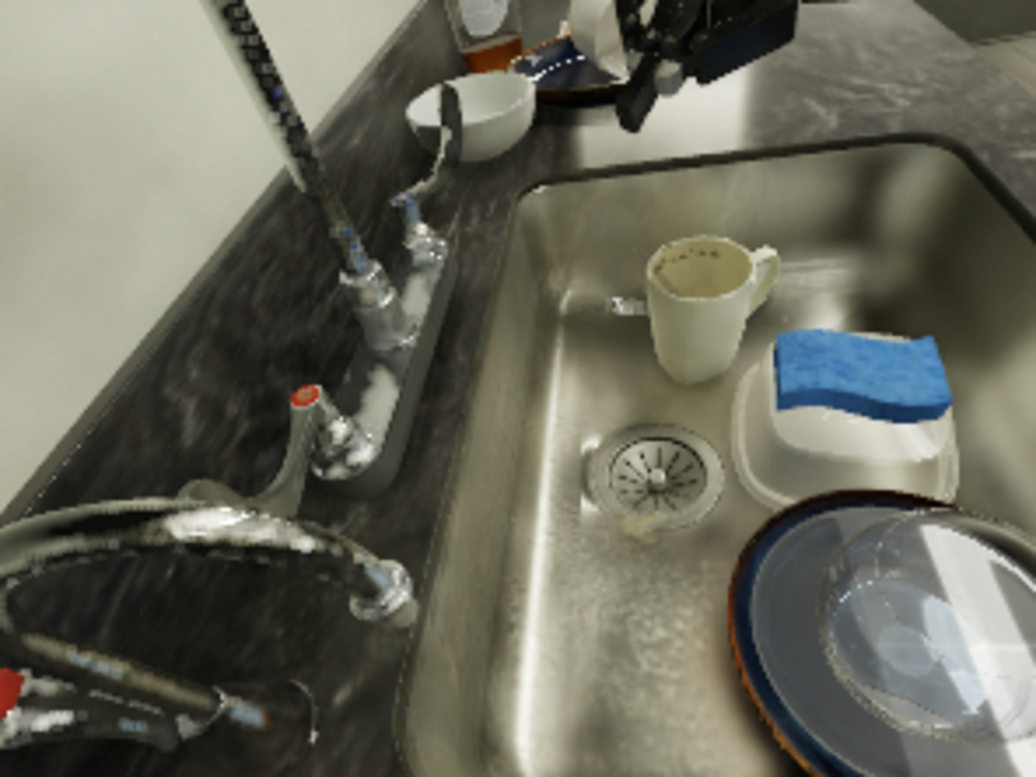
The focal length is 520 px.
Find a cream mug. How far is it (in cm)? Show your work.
Pixel: (715, 271)
Endpoints: (714, 238), (714, 377)
Size in the image = 377 − 238 = 139 px
Actual size ≈ 12.8 cm
Distance from the camera = focal length × actual size ÷ size in the image = 520 × 12.8 ÷ 139 = 47.9 cm
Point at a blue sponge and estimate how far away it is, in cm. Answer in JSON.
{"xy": [894, 383], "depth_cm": 38.6}
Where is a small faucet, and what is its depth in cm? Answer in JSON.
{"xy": [253, 750], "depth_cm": 20.4}
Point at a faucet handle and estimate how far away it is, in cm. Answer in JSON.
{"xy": [442, 169], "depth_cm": 41.8}
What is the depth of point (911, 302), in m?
0.52
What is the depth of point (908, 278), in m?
0.54
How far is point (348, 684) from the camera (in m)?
0.24
